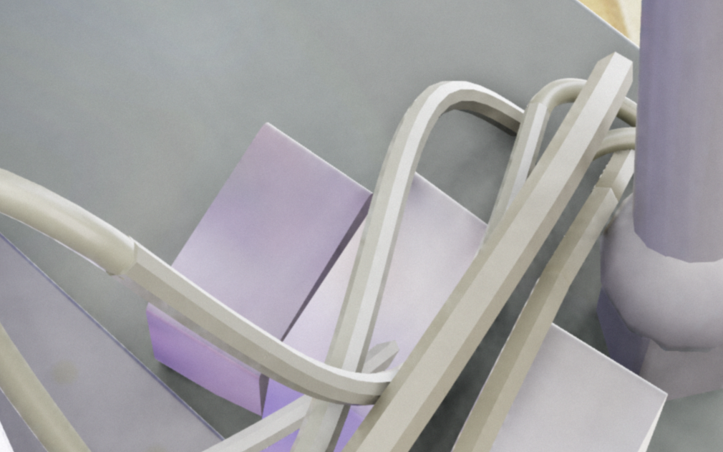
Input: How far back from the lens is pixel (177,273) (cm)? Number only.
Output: 22.9
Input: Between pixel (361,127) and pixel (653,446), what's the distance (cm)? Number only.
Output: 9.1
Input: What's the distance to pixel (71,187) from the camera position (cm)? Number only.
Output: 41.2
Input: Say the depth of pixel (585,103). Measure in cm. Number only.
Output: 35.9
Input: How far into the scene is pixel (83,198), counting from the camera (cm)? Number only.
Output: 41.0
